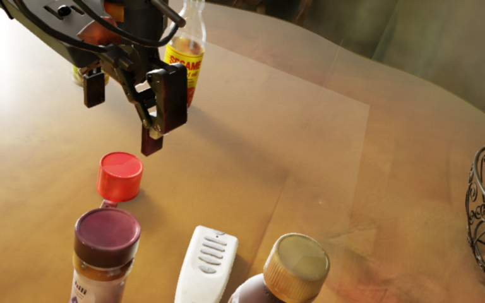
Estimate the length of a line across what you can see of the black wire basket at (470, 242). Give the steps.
Actual size ≈ 13.4 cm
Edges: (475, 155), (475, 258)
Size in pixels = 258 − 155 = 103 px
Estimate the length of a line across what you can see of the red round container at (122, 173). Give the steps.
Actual size ≈ 4.8 cm
Edges: (97, 177), (140, 184)
Size in pixels = √((140 − 97)² + (184 − 177)²) = 44 px
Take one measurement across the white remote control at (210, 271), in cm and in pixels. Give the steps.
Actual size ≈ 4.7 cm
Edges: (183, 262), (228, 277)
Size in pixels = √((228 − 183)² + (277 − 262)²) = 47 px
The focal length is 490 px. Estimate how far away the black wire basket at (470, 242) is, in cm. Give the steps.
Depth = focal length × actual size / size in pixels = 490 × 13.4 / 103 = 63.7 cm
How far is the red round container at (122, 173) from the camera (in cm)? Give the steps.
Depth = focal length × actual size / size in pixels = 490 × 4.8 / 44 = 53.5 cm
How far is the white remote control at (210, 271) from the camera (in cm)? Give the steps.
Depth = focal length × actual size / size in pixels = 490 × 4.7 / 47 = 49.0 cm
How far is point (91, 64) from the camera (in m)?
0.455
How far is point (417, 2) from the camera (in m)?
2.071
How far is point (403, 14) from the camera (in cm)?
214.0
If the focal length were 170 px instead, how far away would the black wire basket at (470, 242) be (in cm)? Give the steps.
Depth = focal length × actual size / size in pixels = 170 × 13.4 / 103 = 22.1 cm
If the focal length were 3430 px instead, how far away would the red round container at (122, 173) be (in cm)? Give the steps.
Depth = focal length × actual size / size in pixels = 3430 × 4.8 / 44 = 374.2 cm
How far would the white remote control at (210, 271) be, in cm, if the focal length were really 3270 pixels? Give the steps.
Depth = focal length × actual size / size in pixels = 3270 × 4.7 / 47 = 327.0 cm
